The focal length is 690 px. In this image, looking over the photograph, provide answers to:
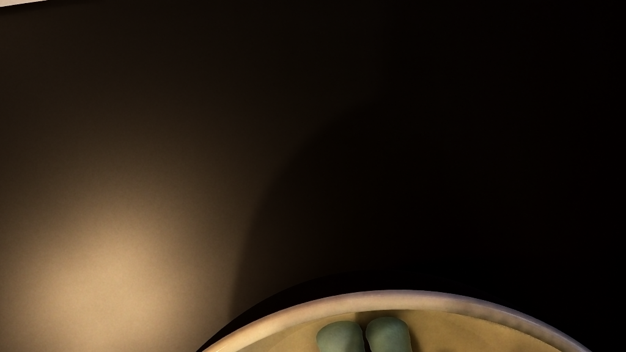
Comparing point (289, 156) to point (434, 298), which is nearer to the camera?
point (434, 298)

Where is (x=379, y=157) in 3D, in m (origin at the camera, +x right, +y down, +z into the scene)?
(0.017, -0.005, 0.177)

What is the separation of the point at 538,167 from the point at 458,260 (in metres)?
0.032

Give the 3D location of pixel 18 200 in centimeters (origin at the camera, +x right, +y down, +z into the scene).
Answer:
(-7.7, 0.6, 17.9)

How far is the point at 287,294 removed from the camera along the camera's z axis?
0.135 m

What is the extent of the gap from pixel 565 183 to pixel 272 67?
82mm

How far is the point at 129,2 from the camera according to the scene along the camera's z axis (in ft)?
0.551

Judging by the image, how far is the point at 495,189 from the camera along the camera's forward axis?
0.179 m

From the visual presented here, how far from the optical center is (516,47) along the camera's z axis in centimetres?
17.1

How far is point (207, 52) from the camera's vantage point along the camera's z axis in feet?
0.560

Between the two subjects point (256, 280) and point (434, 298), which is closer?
point (434, 298)

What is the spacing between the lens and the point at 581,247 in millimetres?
183

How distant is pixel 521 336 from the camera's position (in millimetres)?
147

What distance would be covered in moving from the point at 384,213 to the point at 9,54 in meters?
0.103

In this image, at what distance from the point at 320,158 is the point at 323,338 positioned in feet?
0.150

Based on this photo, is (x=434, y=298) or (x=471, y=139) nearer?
(x=434, y=298)

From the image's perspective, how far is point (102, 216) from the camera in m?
0.180

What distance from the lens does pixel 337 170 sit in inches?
7.00

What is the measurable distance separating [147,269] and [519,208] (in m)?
0.100

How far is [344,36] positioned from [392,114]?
0.91 inches

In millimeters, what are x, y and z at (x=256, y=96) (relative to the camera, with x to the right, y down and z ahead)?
(-14, -20, 173)
